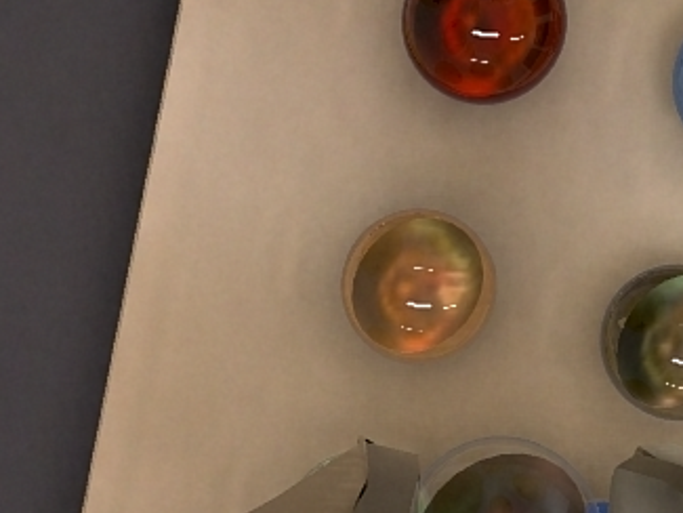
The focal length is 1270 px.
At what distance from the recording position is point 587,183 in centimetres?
11.6

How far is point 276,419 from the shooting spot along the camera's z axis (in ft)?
0.405

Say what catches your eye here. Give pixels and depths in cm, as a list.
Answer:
- copper marble [402,308]: 10.8 cm
- dark red marble [503,7]: 10.1 cm
- smoky brown marble [648,324]: 11.0 cm

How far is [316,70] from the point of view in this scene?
114mm

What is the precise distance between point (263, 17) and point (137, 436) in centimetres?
4.2

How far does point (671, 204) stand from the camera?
116 mm

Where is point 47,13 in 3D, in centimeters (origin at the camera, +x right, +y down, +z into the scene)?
(-2.8, -2.3, 12.1)

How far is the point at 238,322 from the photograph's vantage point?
12.1 centimetres

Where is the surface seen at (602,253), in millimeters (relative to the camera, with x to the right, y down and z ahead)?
(24, 0, 118)

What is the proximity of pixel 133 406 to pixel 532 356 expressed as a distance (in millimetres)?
38

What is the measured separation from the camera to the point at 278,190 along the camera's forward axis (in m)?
0.117

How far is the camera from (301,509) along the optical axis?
6.6cm

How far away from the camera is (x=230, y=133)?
0.381 ft
